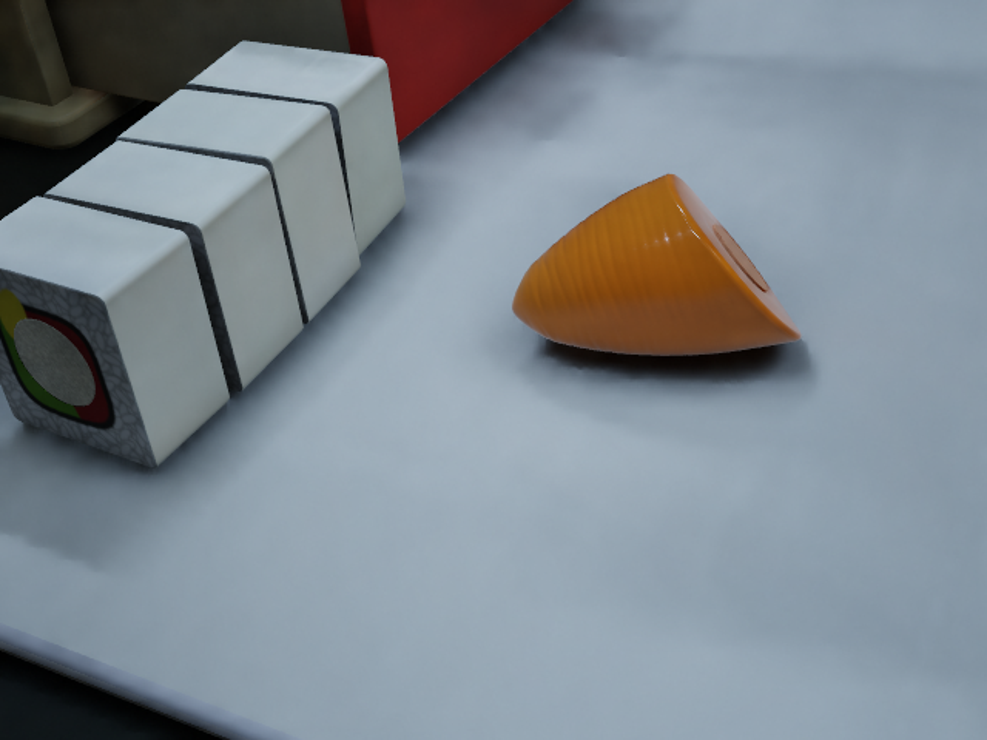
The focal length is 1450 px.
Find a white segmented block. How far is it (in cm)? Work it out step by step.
Location: (130, 355)
Endpoints: (114, 214), (114, 454)
Size in the image = 454 − 214 = 240 px
Actual size ≈ 4.3 cm
Depth = focal length × actual size / size in the image = 1450 × 4.3 / 240 = 26.0 cm
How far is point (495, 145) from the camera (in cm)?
34.1
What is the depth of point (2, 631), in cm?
23.0
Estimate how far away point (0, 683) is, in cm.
22.9
